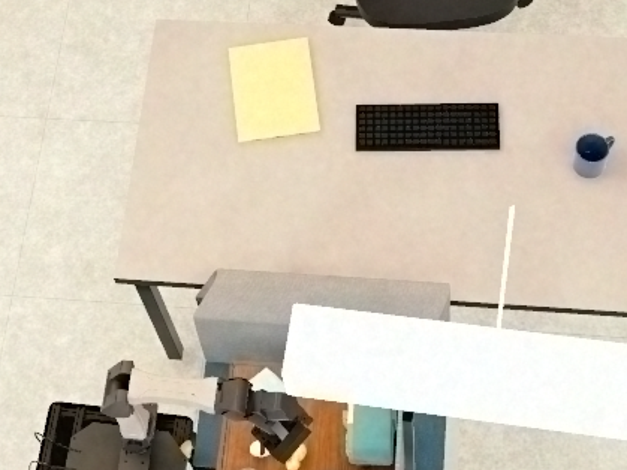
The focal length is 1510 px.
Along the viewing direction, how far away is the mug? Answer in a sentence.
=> The mug is at a depth of 3.71 m.
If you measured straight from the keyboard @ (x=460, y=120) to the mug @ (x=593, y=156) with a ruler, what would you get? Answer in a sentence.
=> A string stretched from the keyboard @ (x=460, y=120) to the mug @ (x=593, y=156) would measure 0.34 m.
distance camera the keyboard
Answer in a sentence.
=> The range from the camera to the keyboard is 3.79 m.
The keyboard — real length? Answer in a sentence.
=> The length of the keyboard is about 0.36 m.
